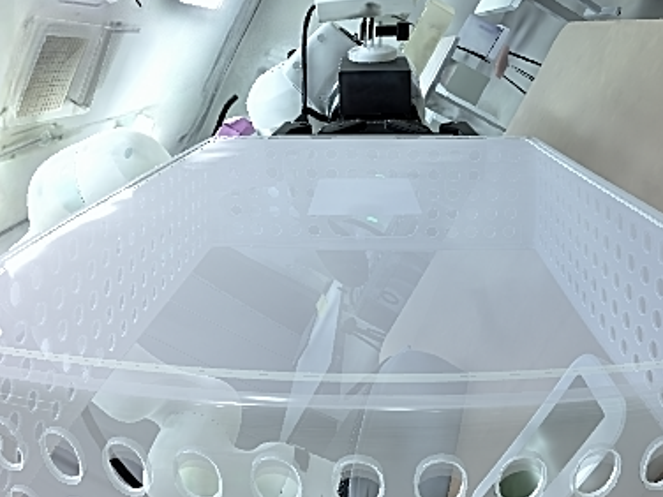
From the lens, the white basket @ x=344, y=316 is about eleven centimetres away.
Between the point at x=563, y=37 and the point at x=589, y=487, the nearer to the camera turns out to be the point at x=589, y=487.
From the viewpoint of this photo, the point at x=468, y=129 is forty centimetres away.
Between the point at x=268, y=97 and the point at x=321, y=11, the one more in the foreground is the point at x=321, y=11.
